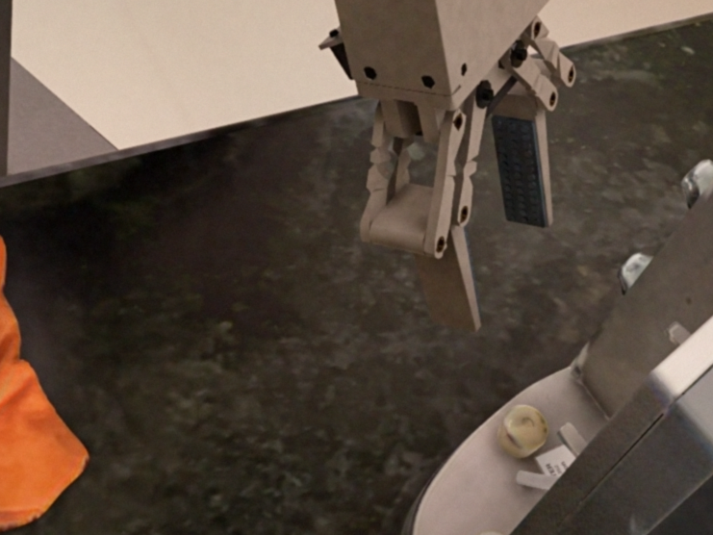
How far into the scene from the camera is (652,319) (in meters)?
0.541

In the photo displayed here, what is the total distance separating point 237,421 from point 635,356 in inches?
7.56

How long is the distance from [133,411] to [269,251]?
0.120m

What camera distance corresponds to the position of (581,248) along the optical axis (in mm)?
708

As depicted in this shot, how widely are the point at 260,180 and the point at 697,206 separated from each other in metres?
0.266

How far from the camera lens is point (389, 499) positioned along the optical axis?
586mm

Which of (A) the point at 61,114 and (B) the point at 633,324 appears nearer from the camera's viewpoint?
(B) the point at 633,324

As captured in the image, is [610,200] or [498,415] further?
[610,200]

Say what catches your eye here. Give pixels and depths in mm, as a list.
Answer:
- small cream plastic cap (516, 442): 555 mm

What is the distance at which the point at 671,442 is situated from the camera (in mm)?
350

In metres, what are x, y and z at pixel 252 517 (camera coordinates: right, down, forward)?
(-0.048, 0.115, 0.564)

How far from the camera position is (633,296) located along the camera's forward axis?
0.547m

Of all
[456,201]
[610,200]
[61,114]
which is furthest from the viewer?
[61,114]

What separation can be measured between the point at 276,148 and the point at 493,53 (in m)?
0.283

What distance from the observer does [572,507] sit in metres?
0.401

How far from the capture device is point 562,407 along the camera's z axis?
0.590 m

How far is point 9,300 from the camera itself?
597mm

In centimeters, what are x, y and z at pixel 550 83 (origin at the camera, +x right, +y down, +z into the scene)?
(7.8, -7.4, 48.4)
